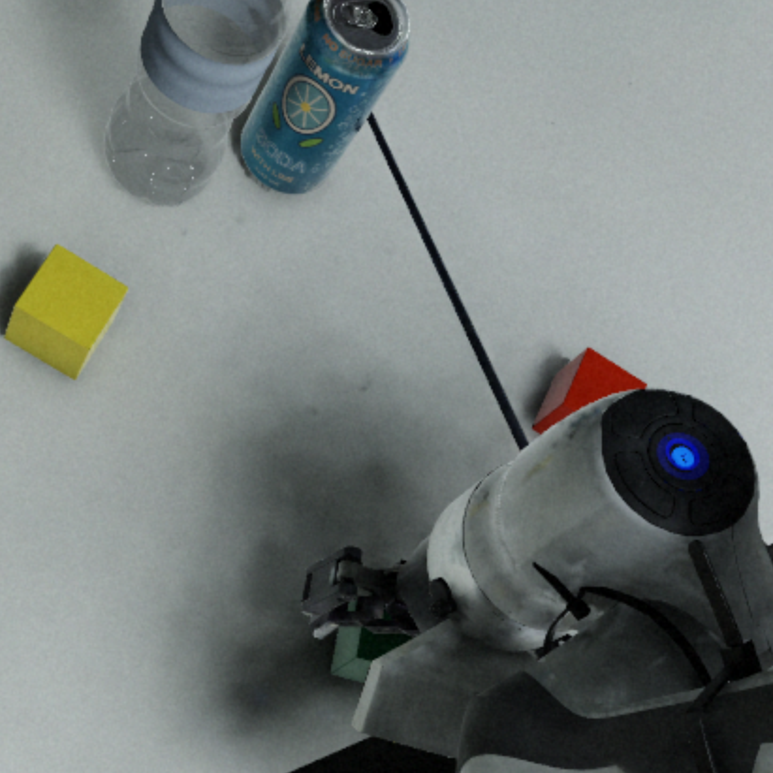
**Question:** Let's figure out how wide the yellow cube @ <85, 292> is.
(1) 0.109 meters
(2) 0.495 meters
(3) 0.232 meters
(4) 0.051 meters
**Answer:** 4

**Question:** how far between the blue can @ <318, 121> and the yellow cube @ <85, 292>
(1) 0.084 meters
(2) 0.180 meters
(3) 0.123 meters
**Answer:** 2

